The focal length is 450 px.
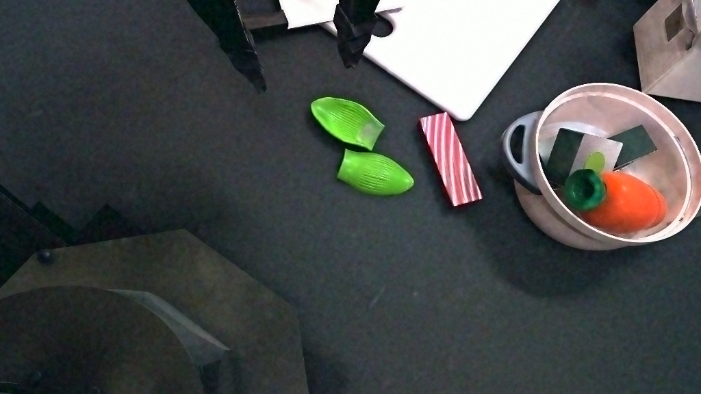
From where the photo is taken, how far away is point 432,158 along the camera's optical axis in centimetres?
34.6

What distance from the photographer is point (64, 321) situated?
0.606 feet

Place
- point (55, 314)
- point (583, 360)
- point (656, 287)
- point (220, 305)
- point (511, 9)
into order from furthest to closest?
1. point (511, 9)
2. point (656, 287)
3. point (583, 360)
4. point (220, 305)
5. point (55, 314)

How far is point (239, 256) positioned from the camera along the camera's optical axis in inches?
12.54

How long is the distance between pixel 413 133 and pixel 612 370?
221 millimetres

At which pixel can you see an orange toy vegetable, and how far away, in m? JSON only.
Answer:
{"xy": [593, 195], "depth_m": 0.273}

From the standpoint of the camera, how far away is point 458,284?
32.4cm

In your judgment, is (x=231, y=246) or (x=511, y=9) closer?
(x=231, y=246)

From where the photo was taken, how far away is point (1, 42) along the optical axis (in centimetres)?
36.0

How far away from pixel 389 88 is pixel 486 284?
173 mm

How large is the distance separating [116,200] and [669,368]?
40.9 centimetres

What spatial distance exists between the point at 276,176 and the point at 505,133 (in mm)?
168

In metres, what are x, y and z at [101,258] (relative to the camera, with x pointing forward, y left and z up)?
(0.266, 0.147, -0.037)

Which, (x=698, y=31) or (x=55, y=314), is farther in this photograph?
(x=698, y=31)

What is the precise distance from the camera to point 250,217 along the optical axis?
1.077 ft

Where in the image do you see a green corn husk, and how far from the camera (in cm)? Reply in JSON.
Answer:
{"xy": [354, 120], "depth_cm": 35.7}

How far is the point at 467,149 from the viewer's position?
0.361m

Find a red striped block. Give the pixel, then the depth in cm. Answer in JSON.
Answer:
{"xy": [460, 180], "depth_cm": 33.9}

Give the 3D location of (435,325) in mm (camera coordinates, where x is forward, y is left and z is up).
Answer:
(313, -59, -89)

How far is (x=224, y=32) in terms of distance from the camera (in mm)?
193
